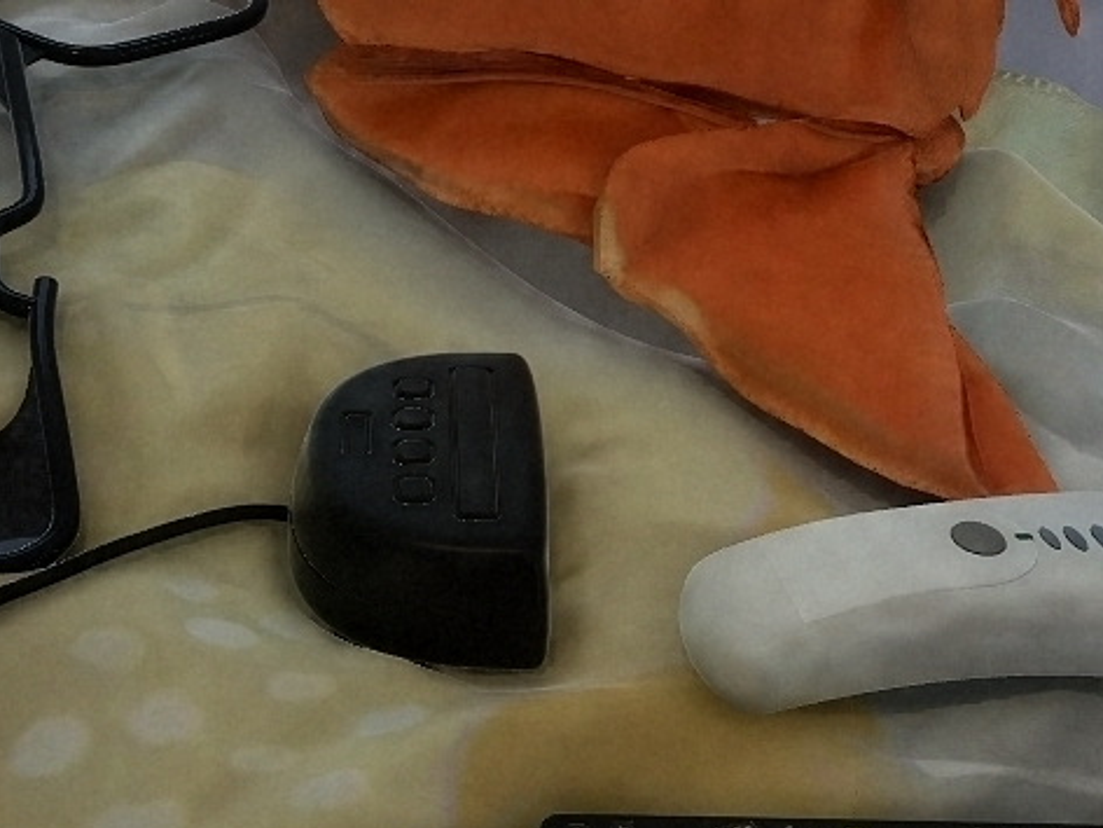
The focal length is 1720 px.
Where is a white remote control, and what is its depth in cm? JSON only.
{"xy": [798, 625], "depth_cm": 41.9}
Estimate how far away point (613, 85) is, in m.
0.599
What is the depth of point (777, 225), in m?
0.564
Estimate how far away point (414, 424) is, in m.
0.454
